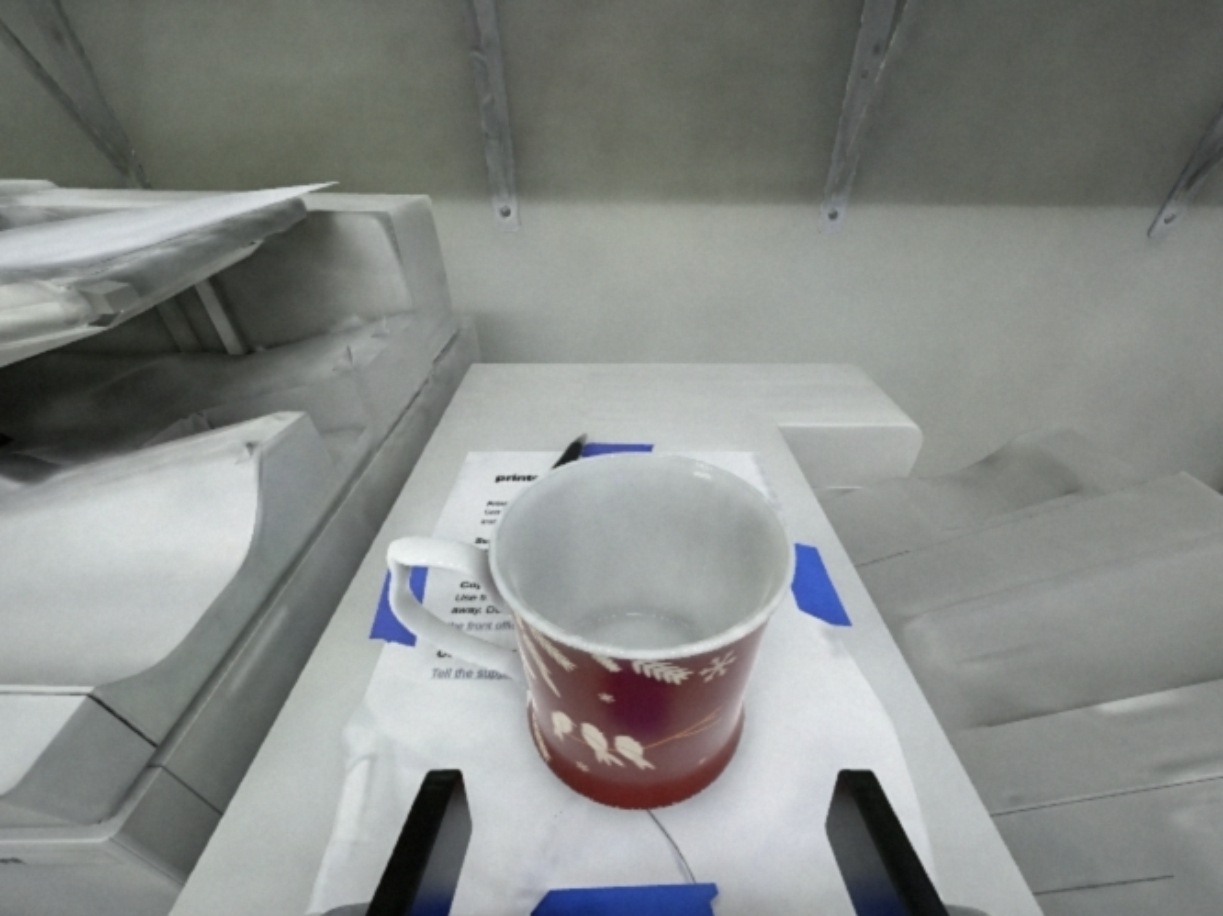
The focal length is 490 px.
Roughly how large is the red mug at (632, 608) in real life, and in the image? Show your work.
Actual span ≈ 11.3 cm
Edges: (516, 492), (743, 719)
Apparent span = √((743 − 516)² + (719 − 492)²) = 321 px
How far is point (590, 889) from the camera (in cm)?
15.9
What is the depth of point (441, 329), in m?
0.47
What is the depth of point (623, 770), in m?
0.16
